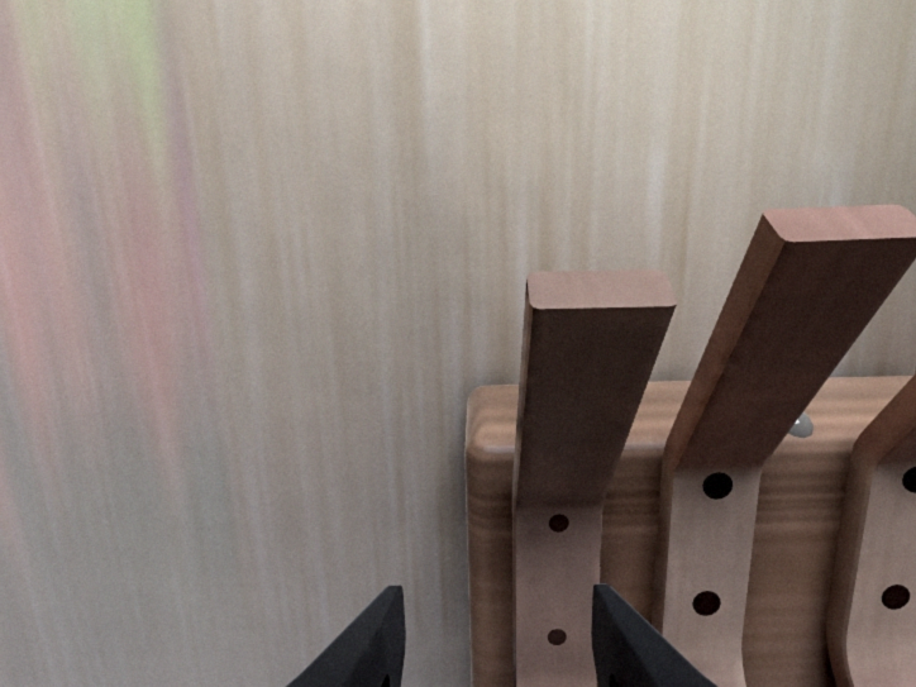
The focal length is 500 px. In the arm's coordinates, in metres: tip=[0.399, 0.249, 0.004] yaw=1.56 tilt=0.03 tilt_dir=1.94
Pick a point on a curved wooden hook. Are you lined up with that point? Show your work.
Curved wooden hook: pixel (774, 340)
Where the gripper would land: (491, 487)
Offset right in the picture ≈ 0.054 m
Offset up in the picture ≈ 0.054 m
Picture right, in the arm's axes = (cos(yaw), sin(yaw)) = (cos(1.56), sin(1.56)) = (0.011, 1.000)
Picture up, in the arm's axes = (-sin(yaw), cos(yaw)) = (-1.000, 0.011)
Move = offset right × picture right + offset up × picture up = 0.054 × (0.011, 1.000) + 0.054 × (-1.000, 0.011) = (-0.053, 0.055) m
Goal = tip + move = (0.399, 0.249) + (-0.053, 0.055) = (0.346, 0.304) m
Distance to move = √((-0.053)² + 0.055²) = 0.076 m
Lined up (within 0.02 m)? 0.076 ≥ 0.02, so no
